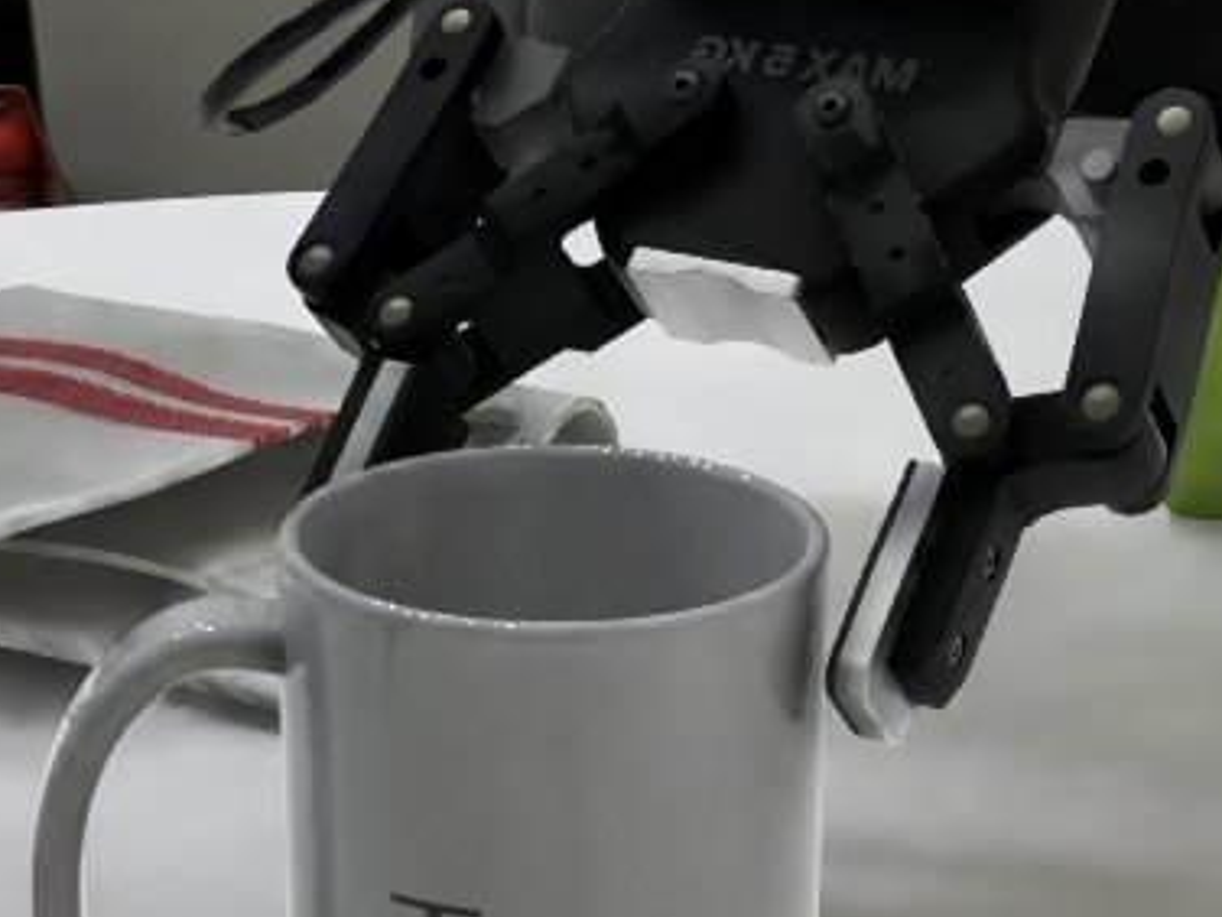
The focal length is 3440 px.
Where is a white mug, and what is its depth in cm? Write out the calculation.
Pixel: (628, 830)
Edges: (35, 819), (818, 845)
Size in pixels = sqrt((818 - 35)**2 + (845 - 819)**2) = 783 px
Real size ~ 11.6 cm
Depth = focal length * real size / size in pixels = 3440 * 11.6 / 783 = 51.0 cm
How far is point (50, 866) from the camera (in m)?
0.51
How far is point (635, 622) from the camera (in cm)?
47.2
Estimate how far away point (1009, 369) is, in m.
0.92
